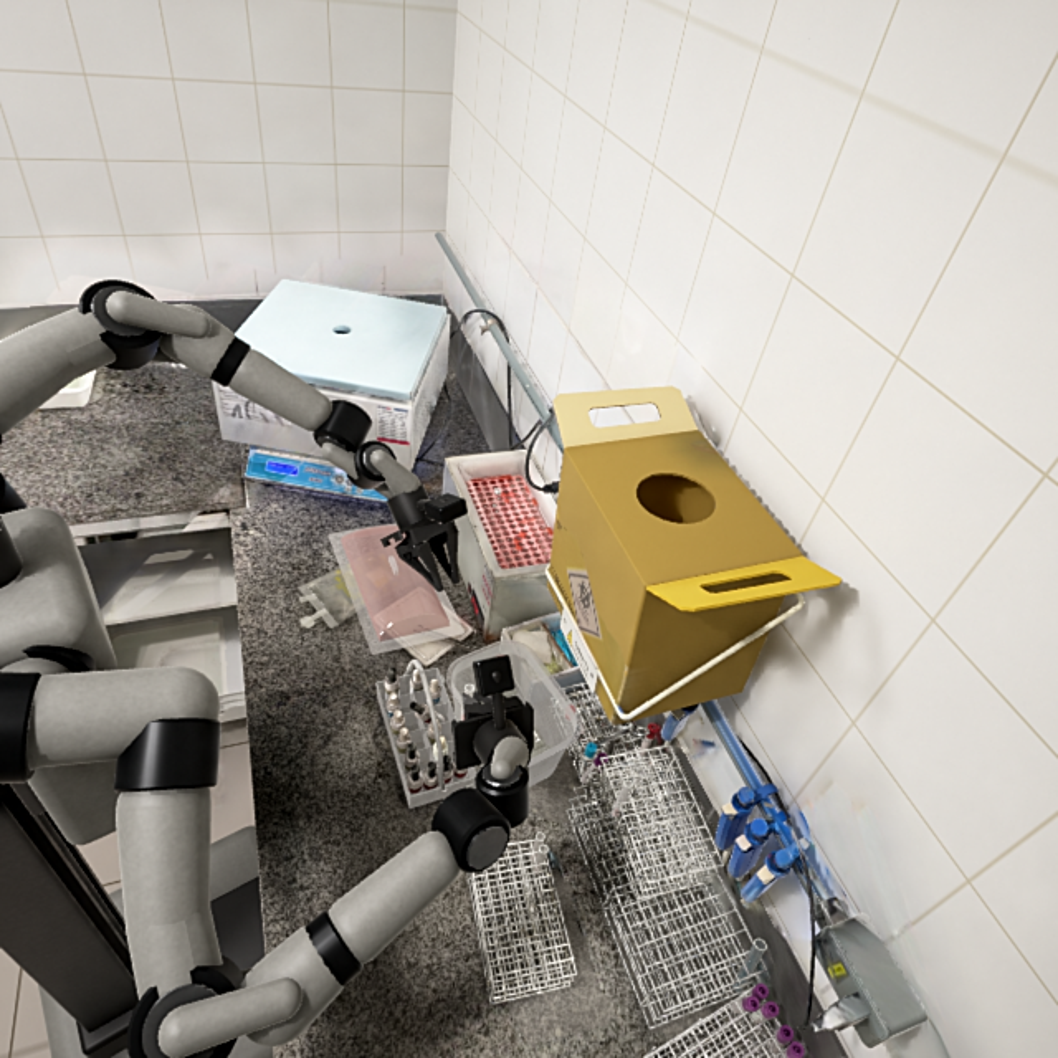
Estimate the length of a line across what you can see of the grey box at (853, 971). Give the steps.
True size ≈ 6.6 cm
Endpoints: (831, 984), (890, 952)
Apparent size = √((890 − 831)² + (984 − 952)²) = 67 px
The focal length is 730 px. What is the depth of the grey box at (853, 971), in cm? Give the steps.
Depth = focal length × true size / apparent size = 730 × 6.6 / 67 = 71.9 cm
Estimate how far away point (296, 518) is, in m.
1.493
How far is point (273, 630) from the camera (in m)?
1.282
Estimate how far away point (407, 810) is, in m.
1.078
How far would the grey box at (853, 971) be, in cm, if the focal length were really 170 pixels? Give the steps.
Depth = focal length × true size / apparent size = 170 × 6.6 / 67 = 16.7 cm
